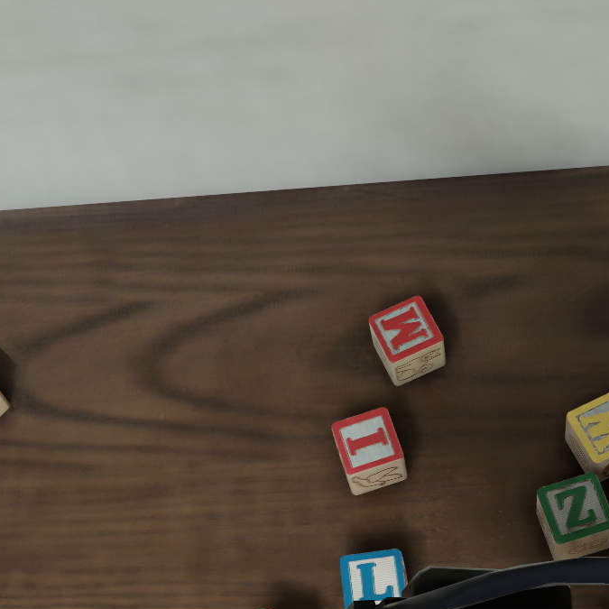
> Note to self: check how much farther the point at (213, 189) is from the camera than the point at (525, 41). In centimetres, please. Roughly is fine.
12
> Camera distance of the point at (123, 379) in centimetres? Roughly is fine.
82
> What's the distance between the point at (335, 212) and the point at (123, 379) in centimetres? Roughly is fine.
15
> Along the viewing direction, how far away is the point at (504, 146) in centimetres? Roughly is fine.
82
